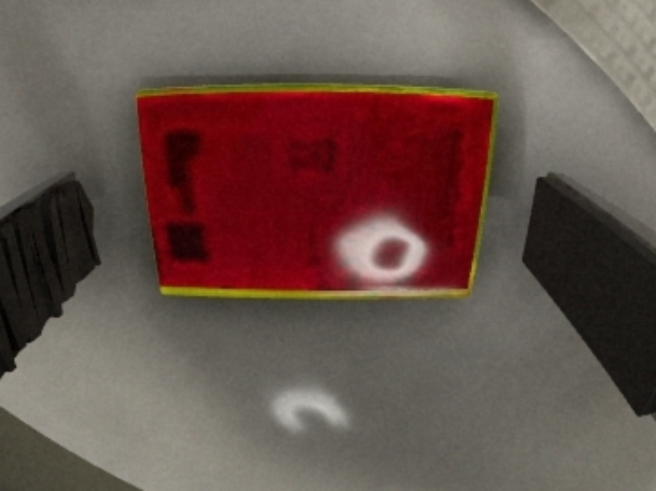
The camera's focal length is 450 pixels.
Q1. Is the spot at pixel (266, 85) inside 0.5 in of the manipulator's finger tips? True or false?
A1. false

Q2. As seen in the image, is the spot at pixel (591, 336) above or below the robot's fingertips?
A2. below

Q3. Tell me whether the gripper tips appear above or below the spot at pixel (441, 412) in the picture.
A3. above

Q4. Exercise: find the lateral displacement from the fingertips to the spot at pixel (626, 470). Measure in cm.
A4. right 14.5 cm

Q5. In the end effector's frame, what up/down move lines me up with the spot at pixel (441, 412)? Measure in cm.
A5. down 7.1 cm

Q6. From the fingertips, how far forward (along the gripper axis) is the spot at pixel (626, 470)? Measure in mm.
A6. 16 mm

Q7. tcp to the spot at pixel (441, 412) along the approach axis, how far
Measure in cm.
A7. 1.6 cm

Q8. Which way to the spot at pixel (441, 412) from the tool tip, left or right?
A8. right

